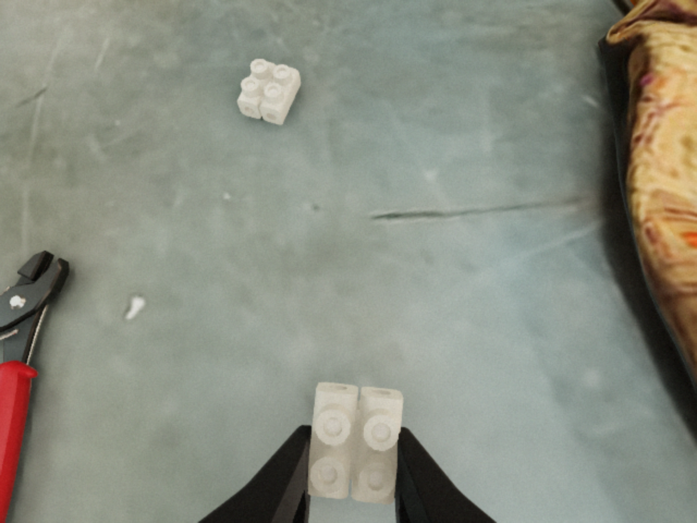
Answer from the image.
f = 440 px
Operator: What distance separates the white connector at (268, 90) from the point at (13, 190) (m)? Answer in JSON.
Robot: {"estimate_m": 0.122}
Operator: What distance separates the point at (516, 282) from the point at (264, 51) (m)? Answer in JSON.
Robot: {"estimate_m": 0.162}
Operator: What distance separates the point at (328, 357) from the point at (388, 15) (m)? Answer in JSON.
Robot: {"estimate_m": 0.173}
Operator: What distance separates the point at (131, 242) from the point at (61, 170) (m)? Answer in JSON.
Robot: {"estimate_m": 0.051}
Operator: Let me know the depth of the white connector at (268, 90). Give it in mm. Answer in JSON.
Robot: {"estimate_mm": 190}
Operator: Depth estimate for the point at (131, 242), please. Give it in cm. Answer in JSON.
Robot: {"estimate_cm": 18.4}
